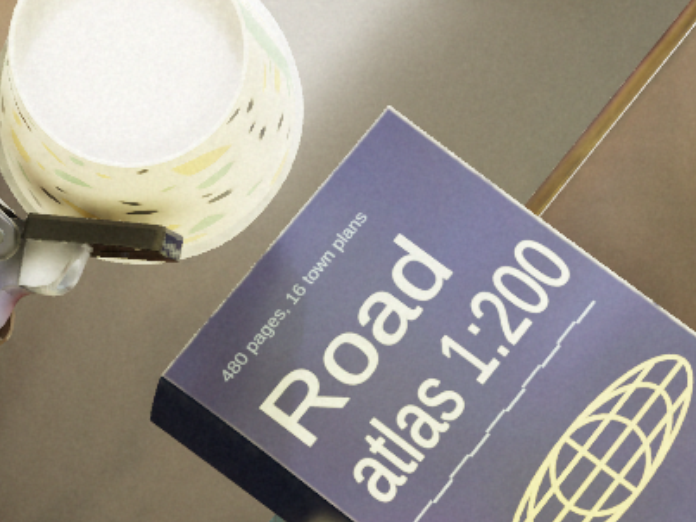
The camera is separated from the navy book at x=650, y=503 by 0.95 m.
In this image, the depth of the white patterned coffee cup at x=194, y=127 is roughly 0.83 m.
A straight line from the navy book at x=650, y=503 to the white patterned coffee cup at x=194, y=127 would be 0.20 m long.
Comparing point x=159, y=80 with point x=494, y=242, the object at greater depth is point x=494, y=242.
The distance from the camera to point x=543, y=344 is 0.97 m.
From the viewpoint of this photo, point x=289, y=95 is 0.92 m away.
Point x=520, y=407 lies at roughly 0.96 m from the camera.
